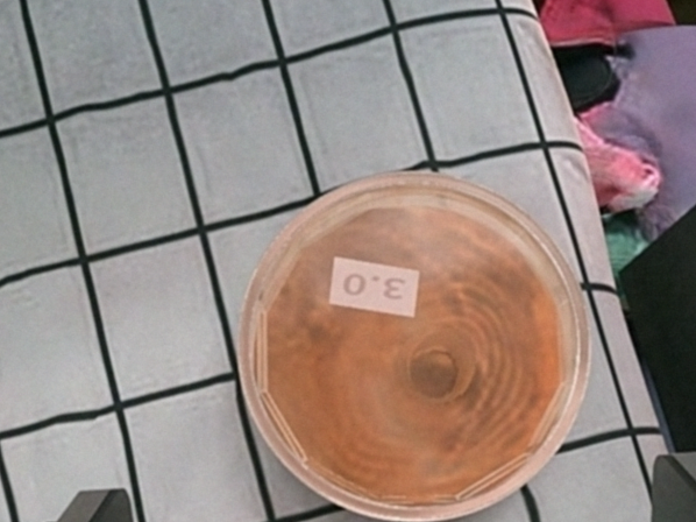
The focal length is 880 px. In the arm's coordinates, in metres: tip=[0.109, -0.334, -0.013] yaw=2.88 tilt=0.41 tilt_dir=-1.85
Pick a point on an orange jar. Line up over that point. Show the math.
Orange jar: at (353, 380)
Going straight down, the gripper lands at: (387, 502)
Offset right in the image ≈ -0.007 m
Offset up in the image ≈ 0.029 m
Image right, in the arm's axes = (cos(yaw), sin(yaw)) = (cos(2.88), sin(2.88)) = (-0.966, 0.259)
Image up, in the arm's axes = (-sin(yaw), cos(yaw)) = (-0.259, -0.966)
Move = offset right · image right + offset up · image up = -0.007 · (-0.966, 0.259) + 0.029 · (-0.259, -0.966) = (-0.001, -0.030) m
Target = tip + move = (0.109, -0.334) + (-0.001, -0.030) = (0.108, -0.364) m
Length of the move = √((-0.001)² + (-0.030)²) = 0.030 m
Lined up before the move (within 0.02 m)? 0.030 ≥ 0.02, so no
